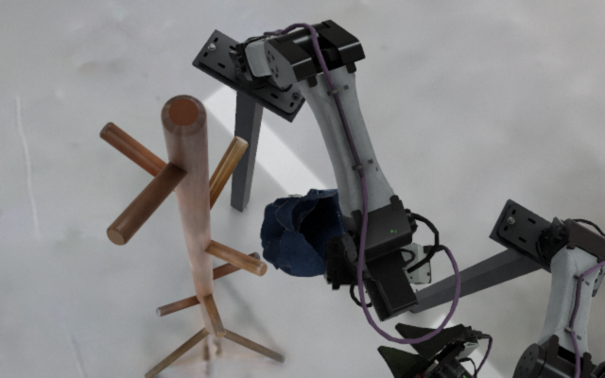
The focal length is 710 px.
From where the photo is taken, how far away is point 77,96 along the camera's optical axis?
226.0 centimetres

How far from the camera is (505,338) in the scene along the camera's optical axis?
221.0cm

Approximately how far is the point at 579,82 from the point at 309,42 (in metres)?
1.852

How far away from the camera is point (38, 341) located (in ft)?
6.738

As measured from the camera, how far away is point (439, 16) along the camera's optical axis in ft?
8.150

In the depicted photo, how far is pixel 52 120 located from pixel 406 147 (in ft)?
3.721

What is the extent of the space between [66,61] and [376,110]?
1.017 m

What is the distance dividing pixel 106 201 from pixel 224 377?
0.641 metres

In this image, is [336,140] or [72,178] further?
[72,178]

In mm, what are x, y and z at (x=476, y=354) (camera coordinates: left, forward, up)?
(-535, 2186, -509)

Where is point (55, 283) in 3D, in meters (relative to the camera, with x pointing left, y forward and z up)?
(0.729, 2.102, -0.278)

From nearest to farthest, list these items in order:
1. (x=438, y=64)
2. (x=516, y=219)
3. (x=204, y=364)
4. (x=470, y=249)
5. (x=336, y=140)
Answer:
(x=336, y=140)
(x=516, y=219)
(x=204, y=364)
(x=470, y=249)
(x=438, y=64)

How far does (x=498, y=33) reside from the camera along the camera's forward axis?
249.3cm

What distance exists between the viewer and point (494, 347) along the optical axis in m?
2.199

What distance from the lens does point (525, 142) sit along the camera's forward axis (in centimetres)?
239.4

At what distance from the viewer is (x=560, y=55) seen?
2498 millimetres

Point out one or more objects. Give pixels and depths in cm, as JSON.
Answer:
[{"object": "brown wooden coat rack", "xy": [188, 135], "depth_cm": 49.6}]
